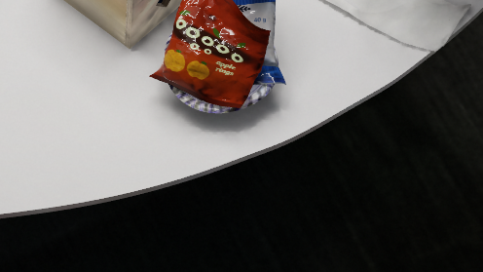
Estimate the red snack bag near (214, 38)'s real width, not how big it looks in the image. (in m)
~0.12 m.
